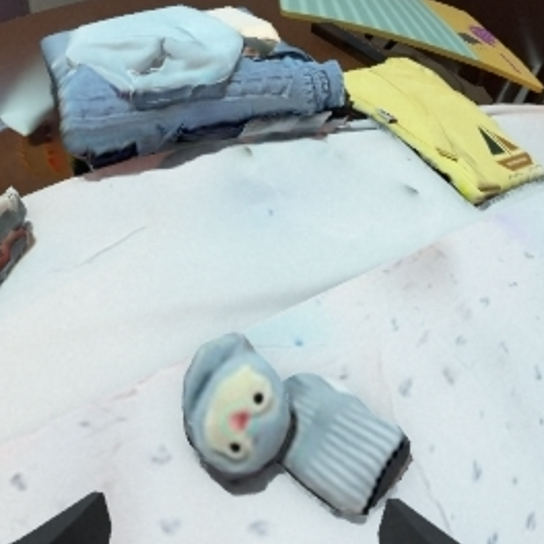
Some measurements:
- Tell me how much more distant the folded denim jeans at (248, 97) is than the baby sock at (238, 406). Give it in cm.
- About 13.3 centimetres
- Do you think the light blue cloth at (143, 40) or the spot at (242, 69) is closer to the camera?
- The light blue cloth at (143, 40)
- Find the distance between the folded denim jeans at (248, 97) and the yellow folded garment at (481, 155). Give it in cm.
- About 21.5 centimetres
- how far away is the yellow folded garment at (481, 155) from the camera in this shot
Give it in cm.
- About 35.3 centimetres
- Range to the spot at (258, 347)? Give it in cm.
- About 21.2 centimetres
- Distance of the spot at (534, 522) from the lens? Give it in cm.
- About 17.2 centimetres
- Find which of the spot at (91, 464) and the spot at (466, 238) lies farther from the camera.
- The spot at (466, 238)
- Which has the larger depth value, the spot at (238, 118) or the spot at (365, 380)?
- The spot at (238, 118)
